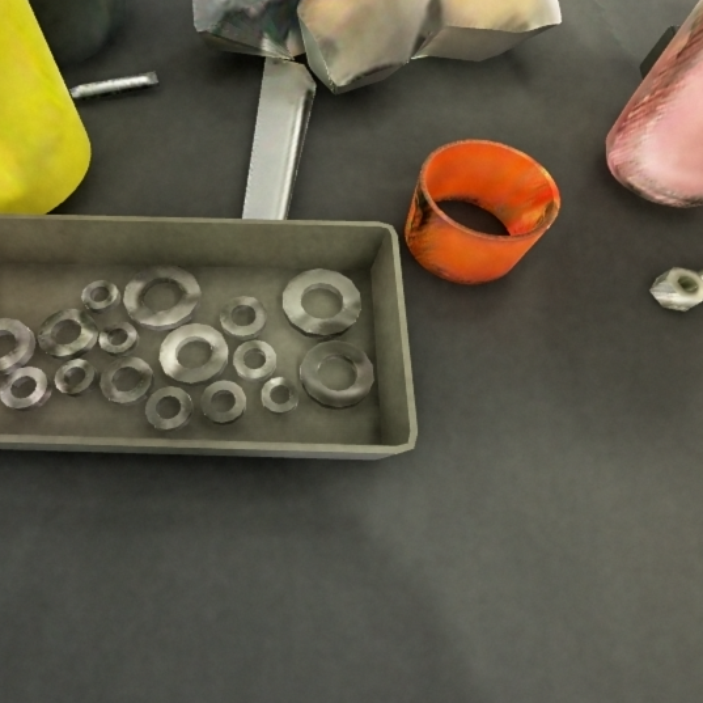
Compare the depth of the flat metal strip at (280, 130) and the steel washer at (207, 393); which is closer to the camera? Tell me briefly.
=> the steel washer
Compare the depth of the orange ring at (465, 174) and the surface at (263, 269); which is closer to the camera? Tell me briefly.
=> the surface at (263, 269)
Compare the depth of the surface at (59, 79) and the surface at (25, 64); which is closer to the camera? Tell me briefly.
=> the surface at (25, 64)
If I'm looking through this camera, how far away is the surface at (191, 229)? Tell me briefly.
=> About 127 mm from the camera.
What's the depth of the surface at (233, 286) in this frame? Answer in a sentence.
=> That's 137 mm.
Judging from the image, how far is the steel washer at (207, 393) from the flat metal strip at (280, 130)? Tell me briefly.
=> ~139 mm
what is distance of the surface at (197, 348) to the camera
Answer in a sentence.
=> The depth is 123 mm.
